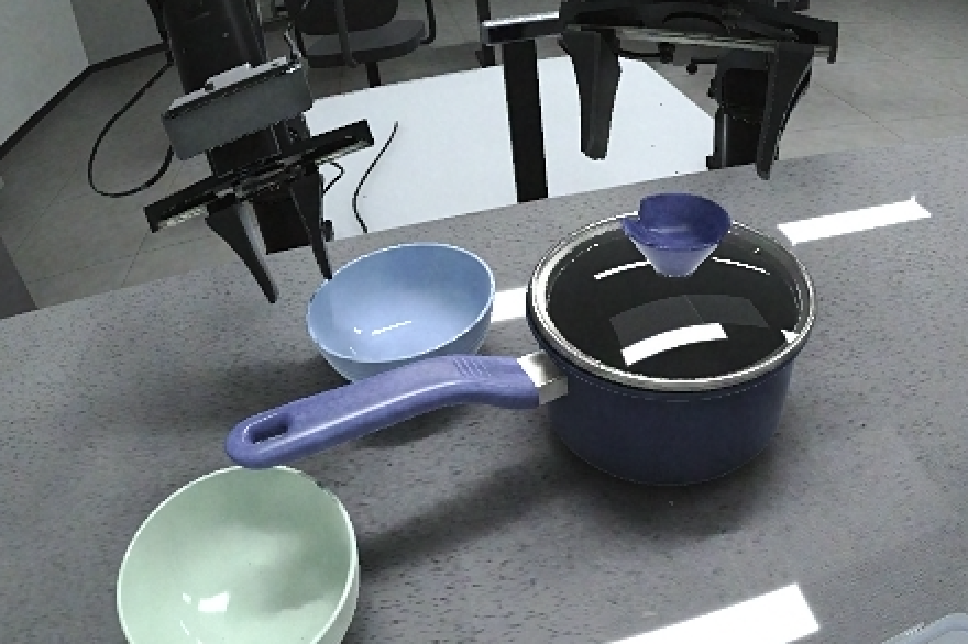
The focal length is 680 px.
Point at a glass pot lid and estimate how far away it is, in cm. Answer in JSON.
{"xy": [614, 319], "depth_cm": 35.5}
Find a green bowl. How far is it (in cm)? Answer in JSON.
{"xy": [223, 627], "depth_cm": 31.5}
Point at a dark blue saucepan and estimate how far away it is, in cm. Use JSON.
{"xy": [709, 425], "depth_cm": 34.8}
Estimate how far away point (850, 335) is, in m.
0.47
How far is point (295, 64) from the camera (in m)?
0.32
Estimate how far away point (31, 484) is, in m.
0.40
